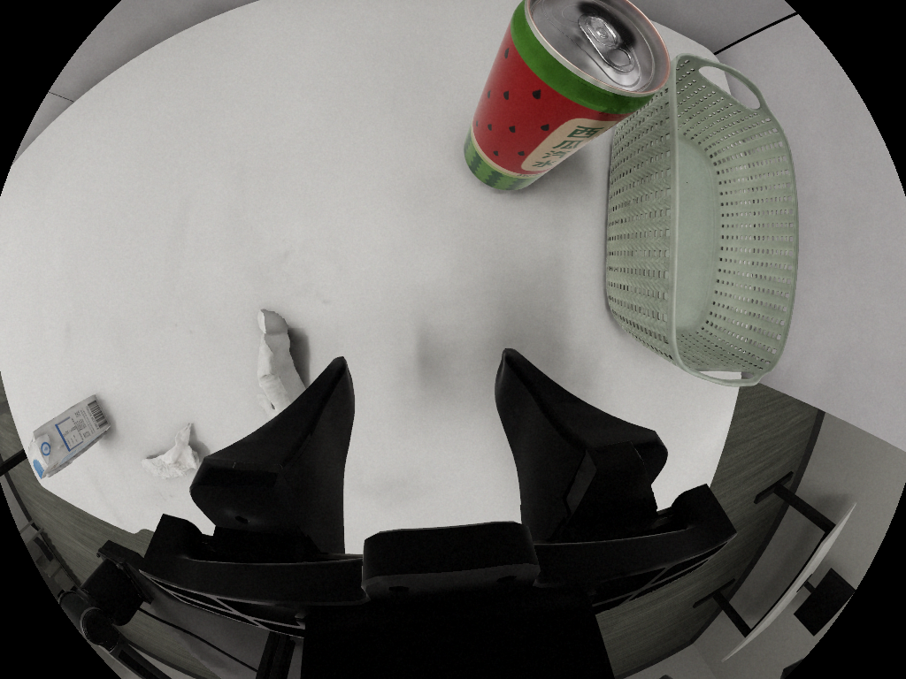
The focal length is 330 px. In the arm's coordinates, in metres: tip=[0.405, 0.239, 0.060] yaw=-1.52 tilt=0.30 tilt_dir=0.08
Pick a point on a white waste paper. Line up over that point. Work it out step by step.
White waste paper: pixel (274, 380)
Going straight down, the gripper lands at: (423, 326)
Error right in the picture ≈ -0.097 m
Error up in the picture ≈ -0.024 m
Picture right, in the arm's axes = (cos(yaw), sin(yaw)) = (cos(-1.52), sin(-1.52)) = (0.051, -0.999)
Picture up, in the arm's axes = (-sin(yaw), cos(yaw)) = (0.999, 0.051)
Move = error right · picture right + error up · picture up = -0.097 · (0.051, -0.999) + (-0.024) · (0.999, 0.051) = (-0.029, 0.096) m
New position = tip + move = (0.405, 0.239) + (-0.029, 0.096) = (0.376, 0.335) m
Distance to move = √((-0.029)² + 0.096²) = 0.100 m
Lined up before the move (within 0.02 m)? 0.100 ≥ 0.02, so no
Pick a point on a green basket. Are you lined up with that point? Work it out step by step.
Green basket: pixel (670, 254)
Going straight down, the gripper lands at: (423, 326)
Error right in the picture ≈ 0.124 m
Error up in the picture ≈ 0.051 m
Picture right, in the arm's axes = (cos(yaw), sin(yaw)) = (cos(-1.52), sin(-1.52)) = (0.051, -0.999)
Picture up, in the arm's axes = (-sin(yaw), cos(yaw)) = (0.999, 0.051)
Move = error right · picture right + error up · picture up = 0.124 · (0.051, -0.999) + 0.051 · (0.999, 0.051) = (0.057, -0.121) m
New position = tip + move = (0.405, 0.239) + (0.057, -0.121) = (0.462, 0.118) m
Distance to move = √(0.057² + (-0.121)²) = 0.134 m
Lined up (within 0.02 m)? 0.134 ≥ 0.02, so no
